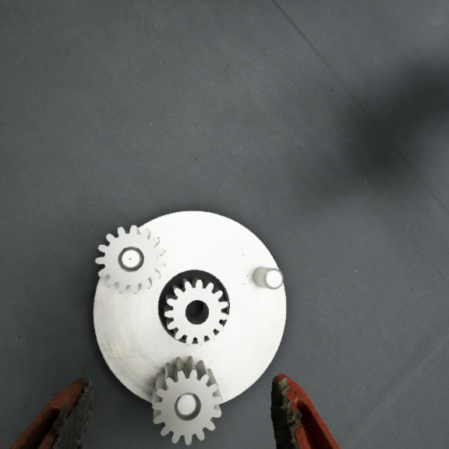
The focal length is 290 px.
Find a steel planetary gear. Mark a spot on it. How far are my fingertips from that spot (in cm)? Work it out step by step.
Where the fingertips would meet: pixel (182, 404), depth ≈ 9.1 cm
Steel planetary gear: pixel (207, 297), depth ≈ 18.8 cm
Forward = object depth - fingertip depth = 18.8 - 9.1 = 9.7 cm
Right of the fingertips ≈ 0.9 cm
Down from the fingertips ≈ -0.9 cm
Straight-line distance = √(forward² + right² + down²) = √(9.7² + 0.9² + (-0.9)²) = 9.8 cm
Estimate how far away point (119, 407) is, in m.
0.196
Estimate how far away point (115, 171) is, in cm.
21.5
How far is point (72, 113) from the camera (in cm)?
21.6
